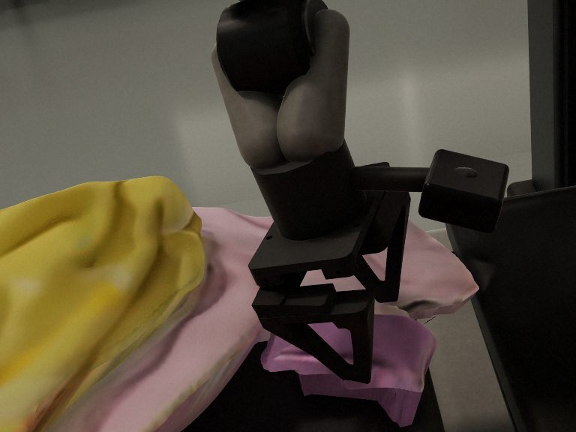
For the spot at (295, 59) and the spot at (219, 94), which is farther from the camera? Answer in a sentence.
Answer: The spot at (219, 94) is more distant.
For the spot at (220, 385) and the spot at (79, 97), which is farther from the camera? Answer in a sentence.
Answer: The spot at (79, 97) is more distant.
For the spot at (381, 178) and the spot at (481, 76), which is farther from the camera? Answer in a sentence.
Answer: The spot at (481, 76) is more distant.
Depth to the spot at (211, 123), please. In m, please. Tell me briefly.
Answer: Close to 1.99 m.
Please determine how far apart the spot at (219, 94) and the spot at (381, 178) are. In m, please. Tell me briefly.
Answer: About 1.74 m apart.
